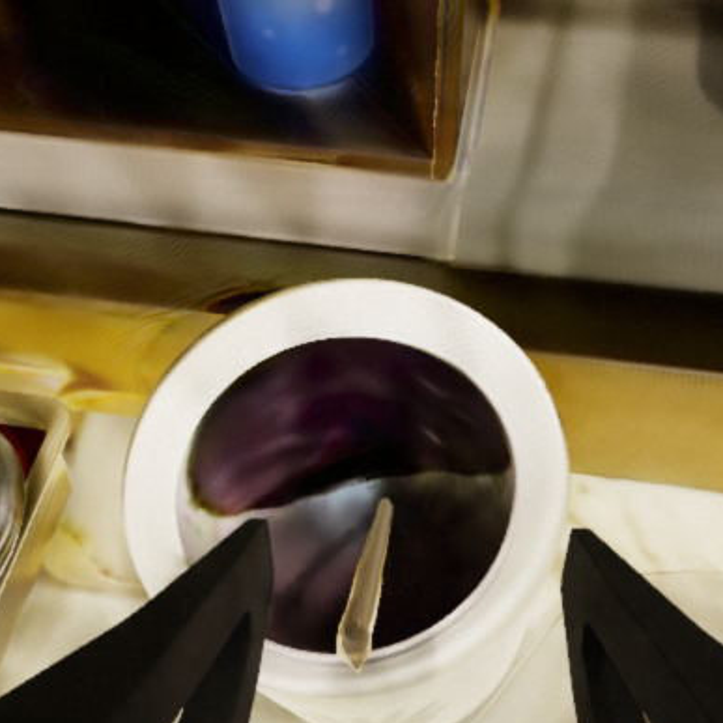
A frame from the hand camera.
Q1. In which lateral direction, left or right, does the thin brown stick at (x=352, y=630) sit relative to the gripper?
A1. Left

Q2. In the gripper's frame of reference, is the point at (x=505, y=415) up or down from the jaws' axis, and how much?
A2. Down 3 centimeters

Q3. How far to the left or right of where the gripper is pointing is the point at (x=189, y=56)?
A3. Left 9 centimeters

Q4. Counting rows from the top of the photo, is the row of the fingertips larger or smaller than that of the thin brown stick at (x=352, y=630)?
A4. Smaller

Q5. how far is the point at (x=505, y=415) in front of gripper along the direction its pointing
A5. 9 centimeters

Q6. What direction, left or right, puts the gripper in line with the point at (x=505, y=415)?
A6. Right

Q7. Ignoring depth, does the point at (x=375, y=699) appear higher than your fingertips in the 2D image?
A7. No

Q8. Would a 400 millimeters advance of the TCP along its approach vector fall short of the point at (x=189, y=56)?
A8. No

